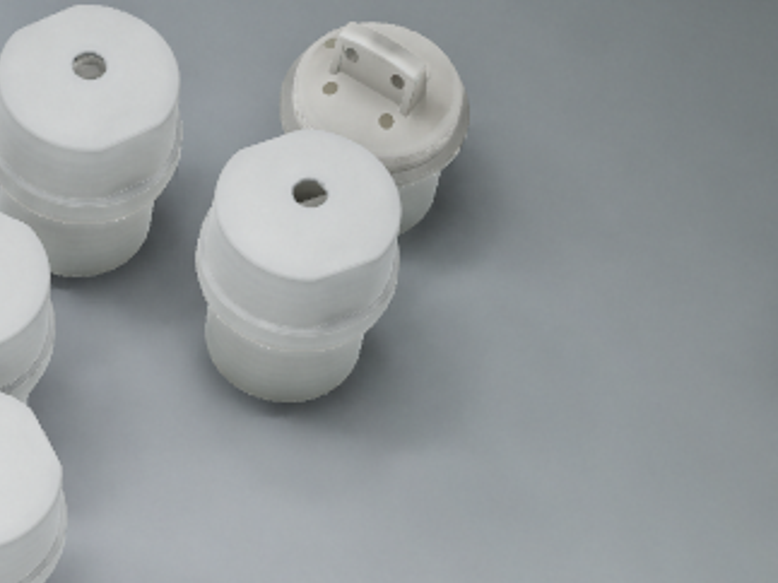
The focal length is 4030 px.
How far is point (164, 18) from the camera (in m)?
1.09
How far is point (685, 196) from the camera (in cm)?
106.5
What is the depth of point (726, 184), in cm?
106.7
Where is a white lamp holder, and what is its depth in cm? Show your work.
Position in the image: (326, 285)
Edges: (293, 348), (303, 130)
Size in the image = sqrt((303 - 293)**2 + (348 - 130)**2) = 218 px
True size ~ 5.4 cm
Distance from the camera = focal length * true size / size in the image = 4030 * 5.4 / 218 = 99.8 cm
